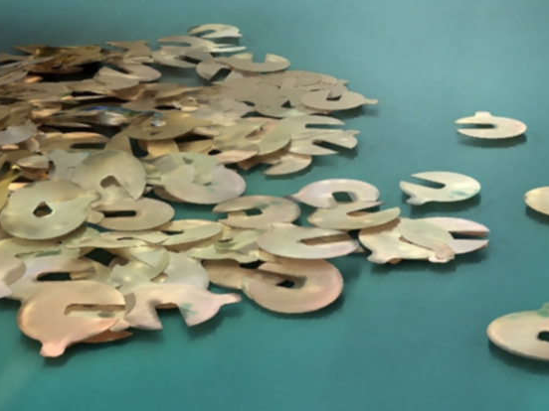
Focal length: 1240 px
| the surface at x=160, y=243 depth from viewpoint | 239 millimeters. |
| estimated 3D distance, the surface at x=160, y=243 to the surface at x=274, y=255 | 23 millimeters. |
| closer: the surface at x=106, y=118 or the surface at x=230, y=272 | The surface at x=230, y=272. |
| sensor-to-surface at x=262, y=109 distance | 324 millimeters. |
| the surface at x=274, y=255 distance from viewpoint | 234 millimeters. |
| closest between the surface at x=281, y=99 and the surface at x=3, y=236 | The surface at x=3, y=236. |
